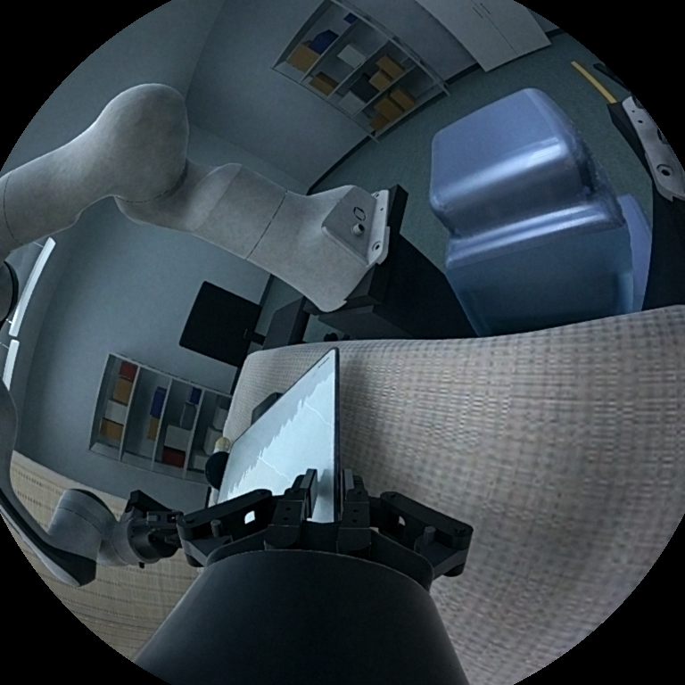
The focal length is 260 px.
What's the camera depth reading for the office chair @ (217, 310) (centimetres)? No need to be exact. roughly 150 centimeters
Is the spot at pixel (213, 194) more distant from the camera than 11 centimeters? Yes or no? yes
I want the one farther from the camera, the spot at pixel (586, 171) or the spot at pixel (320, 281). the spot at pixel (320, 281)
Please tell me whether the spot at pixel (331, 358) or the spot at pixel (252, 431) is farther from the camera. the spot at pixel (252, 431)
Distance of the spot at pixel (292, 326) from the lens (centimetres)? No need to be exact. roughly 134 centimeters
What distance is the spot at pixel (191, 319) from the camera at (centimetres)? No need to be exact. roughly 140 centimeters
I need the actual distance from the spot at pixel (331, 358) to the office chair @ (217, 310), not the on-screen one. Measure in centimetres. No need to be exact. roughly 145 centimeters
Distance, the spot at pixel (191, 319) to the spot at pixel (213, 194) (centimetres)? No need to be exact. roughly 139 centimeters
